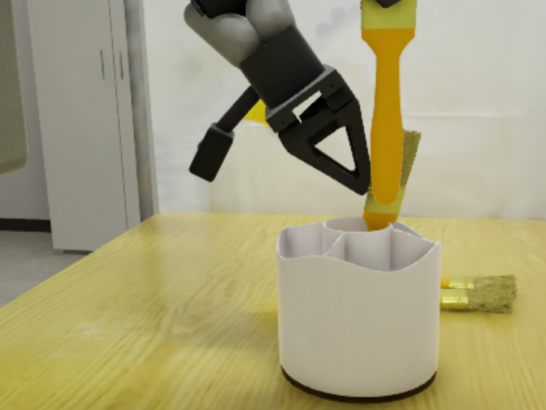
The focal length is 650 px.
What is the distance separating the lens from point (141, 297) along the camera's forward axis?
2.247ft

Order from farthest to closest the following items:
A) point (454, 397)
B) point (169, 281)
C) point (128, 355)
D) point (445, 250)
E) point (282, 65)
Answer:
point (445, 250), point (169, 281), point (128, 355), point (282, 65), point (454, 397)

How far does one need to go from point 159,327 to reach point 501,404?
0.304 meters

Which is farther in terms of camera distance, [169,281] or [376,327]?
[169,281]

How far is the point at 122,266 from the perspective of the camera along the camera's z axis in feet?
2.608

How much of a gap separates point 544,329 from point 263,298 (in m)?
0.265

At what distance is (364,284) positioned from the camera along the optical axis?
1.446 ft

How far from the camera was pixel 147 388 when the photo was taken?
490 mm

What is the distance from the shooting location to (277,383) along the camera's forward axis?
0.493 meters

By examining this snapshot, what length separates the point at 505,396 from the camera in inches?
18.41

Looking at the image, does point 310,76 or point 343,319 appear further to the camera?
point 310,76

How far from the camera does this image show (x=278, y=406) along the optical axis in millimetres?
460

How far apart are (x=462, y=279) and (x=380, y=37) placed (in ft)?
1.121

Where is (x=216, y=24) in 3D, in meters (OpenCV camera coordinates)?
(-0.045, -0.144, 0.523)

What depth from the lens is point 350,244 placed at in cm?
47.3

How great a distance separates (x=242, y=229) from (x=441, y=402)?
1.739 ft

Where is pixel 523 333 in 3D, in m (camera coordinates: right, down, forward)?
(0.217, 0.112, 0.572)
